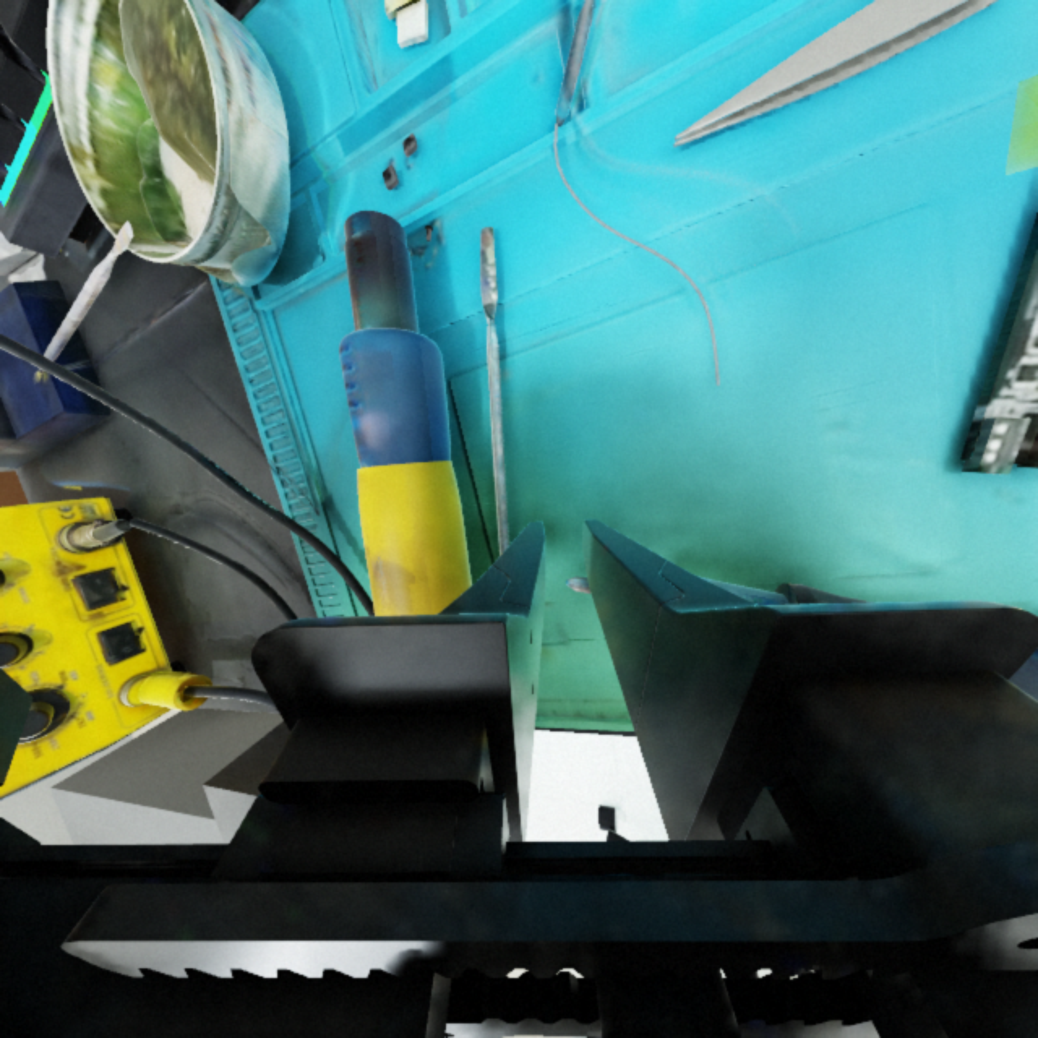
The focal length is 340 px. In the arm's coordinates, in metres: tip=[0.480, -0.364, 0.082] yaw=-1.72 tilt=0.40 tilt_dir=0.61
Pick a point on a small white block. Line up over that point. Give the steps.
Small white block: at (412, 28)
Spot straight below the gripper: (573, 520)
Gap right in the picture ≈ -0.053 m
Gap up in the picture ≈ 0.168 m
Picture right, in the arm's axes = (cos(yaw), sin(yaw)) = (cos(-1.72), sin(-1.72)) = (-0.149, -0.989)
Picture up, in the arm's axes = (-sin(yaw), cos(yaw)) = (0.989, -0.149)
Move = gap right × picture right + gap up × picture up = -0.053 × (-0.149, -0.989) + 0.168 × (0.989, -0.149) = (0.174, 0.027) m
New position = tip + move = (0.480, -0.364) + (0.174, 0.027) = (0.654, -0.337) m
Distance to move = √(0.174² + 0.027²) = 0.176 m
Lined up before the move (within 0.02 m)? 0.176 ≥ 0.02, so no
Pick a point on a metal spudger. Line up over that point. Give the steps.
Metal spudger: at (487, 270)
Spot straight below the gripper: (573, 520)
Gap right in the picture ≈ -0.030 m
Gap up in the picture ≈ 0.092 m
Picture right, in the arm's axes = (cos(yaw), sin(yaw)) = (cos(-1.72), sin(-1.72)) = (-0.149, -0.989)
Picture up, in the arm's axes = (-sin(yaw), cos(yaw)) = (0.989, -0.149)
Move = gap right × picture right + gap up × picture up = -0.030 × (-0.149, -0.989) + 0.092 × (0.989, -0.149) = (0.095, 0.016) m
New position = tip + move = (0.480, -0.364) + (0.095, 0.016) = (0.575, -0.348) m
Distance to move = √(0.095² + 0.016²) = 0.096 m
Lined up before the move (within 0.02 m)? 0.096 ≥ 0.02, so no
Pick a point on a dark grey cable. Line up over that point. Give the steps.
Dark grey cable: at (197, 690)
Spot straight below the gripper: (573, 520)
Gap right in the picture ≈ -0.202 m
Gap up in the picture ≈ -0.094 m
Picture right, in the arm's axes = (cos(yaw), sin(yaw)) = (cos(-1.72), sin(-1.72)) = (-0.149, -0.989)
Picture up, in the arm's axes = (-sin(yaw), cos(yaw)) = (0.989, -0.149)
Move = gap right × picture right + gap up × picture up = -0.202 × (-0.149, -0.989) + (-0.094) × (0.989, -0.149) = (-0.063, 0.214) m
New position = tip + move = (0.480, -0.364) + (-0.063, 0.214) = (0.417, -0.150) m
Distance to move = √((-0.063)² + 0.214²) = 0.223 m
Lined up before the move (within 0.02 m)? 0.223 ≥ 0.02, so no
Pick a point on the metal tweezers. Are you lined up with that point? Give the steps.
Metal tweezers: at (889, 30)
Spot straight below the gripper: (573, 520)
Gap right in the picture ≈ 0.076 m
Gap up in the picture ≈ 0.121 m
Picture right, in the arm's axes = (cos(yaw), sin(yaw)) = (cos(-1.72), sin(-1.72)) = (-0.149, -0.989)
Picture up, in the arm's axes = (-sin(yaw), cos(yaw)) = (0.989, -0.149)
Move = gap right × picture right + gap up × picture up = 0.076 × (-0.149, -0.989) + 0.121 × (0.989, -0.149) = (0.108, -0.093) m
New position = tip + move = (0.480, -0.364) + (0.108, -0.093) = (0.588, -0.457) m
Distance to move = √(0.108² + (-0.093)²) = 0.143 m
Lined up (within 0.02 m)? 0.143 ≥ 0.02, so no
